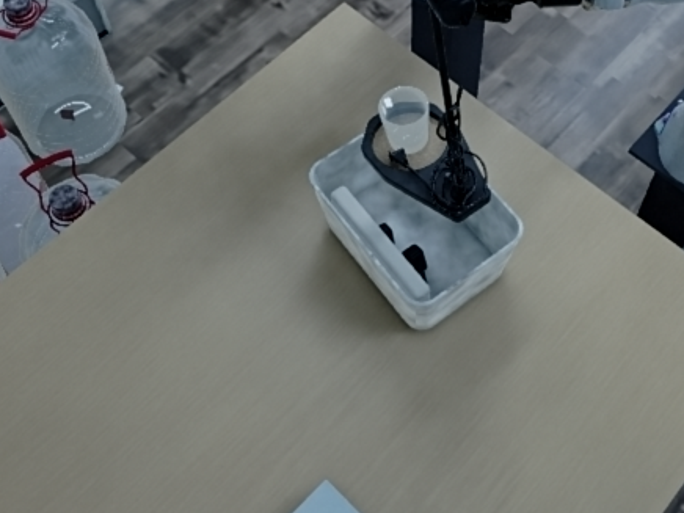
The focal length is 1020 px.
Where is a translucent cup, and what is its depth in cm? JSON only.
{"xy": [403, 107], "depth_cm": 154.3}
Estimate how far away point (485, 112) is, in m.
1.87
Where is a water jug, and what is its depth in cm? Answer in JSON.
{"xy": [44, 46], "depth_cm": 229.4}
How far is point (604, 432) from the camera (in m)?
1.56
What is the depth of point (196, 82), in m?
2.79
